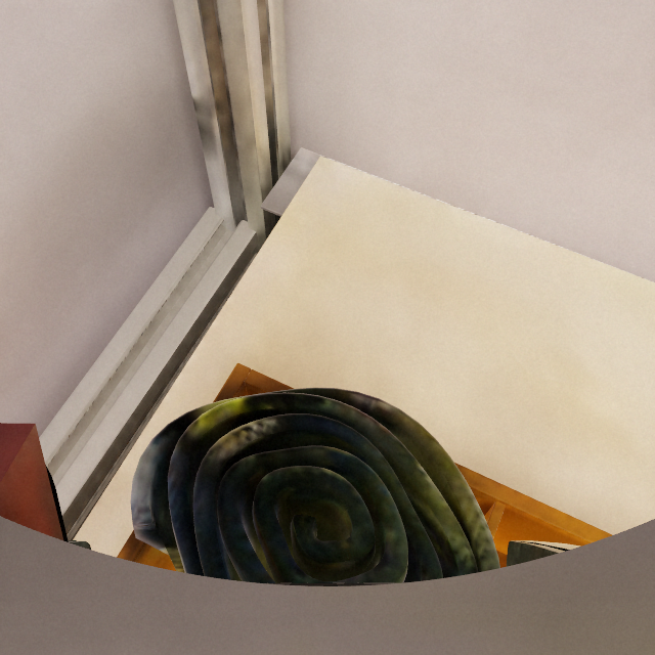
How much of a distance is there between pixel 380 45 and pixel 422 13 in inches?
0.94

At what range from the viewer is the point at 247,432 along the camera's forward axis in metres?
0.180

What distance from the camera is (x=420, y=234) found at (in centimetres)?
30.8

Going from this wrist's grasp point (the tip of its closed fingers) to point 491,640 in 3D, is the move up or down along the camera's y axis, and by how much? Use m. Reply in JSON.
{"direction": "up", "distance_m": 0.032}

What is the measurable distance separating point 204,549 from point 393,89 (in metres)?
0.198

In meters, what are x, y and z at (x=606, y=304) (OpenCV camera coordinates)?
(0.113, -0.009, 0.292)

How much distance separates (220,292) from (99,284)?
0.059 m

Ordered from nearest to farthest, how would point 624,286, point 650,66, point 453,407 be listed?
point 650,66
point 453,407
point 624,286

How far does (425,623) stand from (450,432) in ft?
0.827

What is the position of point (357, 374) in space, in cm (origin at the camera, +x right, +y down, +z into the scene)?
(1.2, 1.8, 27.5)

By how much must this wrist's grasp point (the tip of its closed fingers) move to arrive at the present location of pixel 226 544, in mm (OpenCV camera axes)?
(-18, 12, 28)

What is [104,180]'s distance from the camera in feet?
0.928

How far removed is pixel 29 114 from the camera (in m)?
0.230

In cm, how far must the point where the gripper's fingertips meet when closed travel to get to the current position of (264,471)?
3.7

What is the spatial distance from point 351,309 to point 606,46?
12.9 centimetres

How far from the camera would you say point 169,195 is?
33.6 cm

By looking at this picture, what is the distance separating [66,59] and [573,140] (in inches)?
7.14

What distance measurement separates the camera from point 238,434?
0.588ft

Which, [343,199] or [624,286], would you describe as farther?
[343,199]

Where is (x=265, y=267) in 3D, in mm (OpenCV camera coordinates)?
(-26, -25, 299)

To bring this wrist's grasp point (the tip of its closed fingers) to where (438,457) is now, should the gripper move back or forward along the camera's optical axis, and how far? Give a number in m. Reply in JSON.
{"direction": "forward", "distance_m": 0.038}

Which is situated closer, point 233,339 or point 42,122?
point 42,122

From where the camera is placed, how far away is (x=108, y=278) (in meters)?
0.316

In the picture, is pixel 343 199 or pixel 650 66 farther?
pixel 343 199

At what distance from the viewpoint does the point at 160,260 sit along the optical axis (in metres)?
0.353

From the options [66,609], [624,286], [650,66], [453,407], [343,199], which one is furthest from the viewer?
[343,199]

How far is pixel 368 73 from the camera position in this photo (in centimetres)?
28.7
